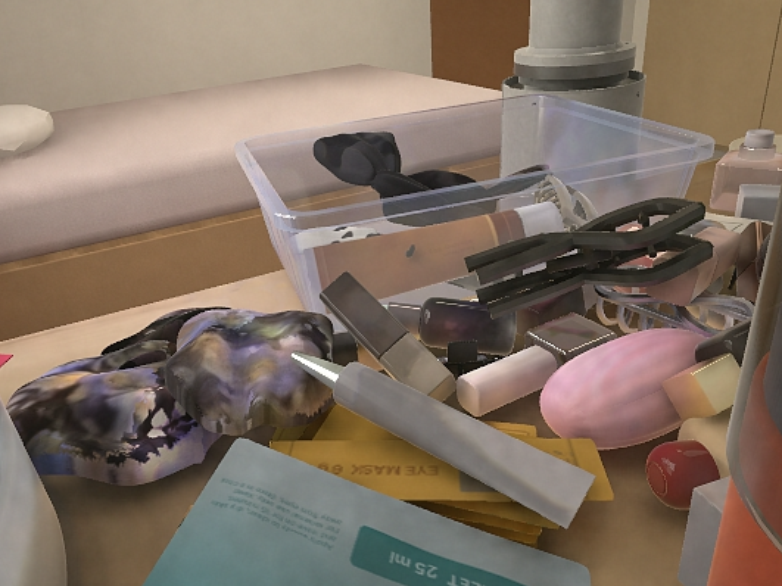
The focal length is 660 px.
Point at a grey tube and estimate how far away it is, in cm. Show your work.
Pixel: (446, 440)
Edge pixels: (290, 357), (581, 502)
Apparent size = sqrt((581 - 290)^2 + (502 - 357)^2) = 325 px
Physical size ≈ 12.1 cm
Distance = focal length * physical size / apparent size = 660 * 12.1 / 325 = 24.6 cm
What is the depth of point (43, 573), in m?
0.21
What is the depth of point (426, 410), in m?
0.24
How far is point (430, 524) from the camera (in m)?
0.22
